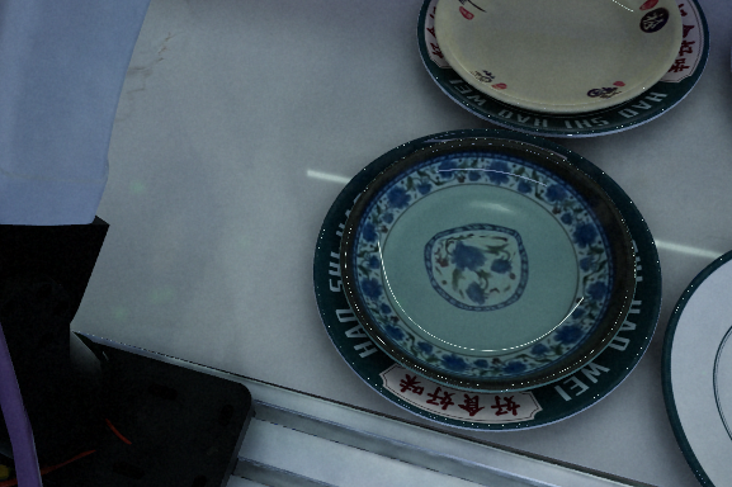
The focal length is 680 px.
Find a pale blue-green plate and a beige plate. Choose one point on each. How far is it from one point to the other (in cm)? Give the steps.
Pale blue-green plate: pixel (428, 237), depth ≈ 37.9 cm
Beige plate: pixel (596, 27), depth ≈ 44.3 cm
Offset across the image ≈ 18.5 cm
Depth offset = 44.3 - 37.9 = 6.4 cm
Straight-line distance = √(offset across the image² + depth offset²) = √(18.5² + 6.4²) = 19.6 cm
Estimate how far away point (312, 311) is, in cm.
37.8
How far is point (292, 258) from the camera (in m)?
0.396
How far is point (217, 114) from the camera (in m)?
0.455
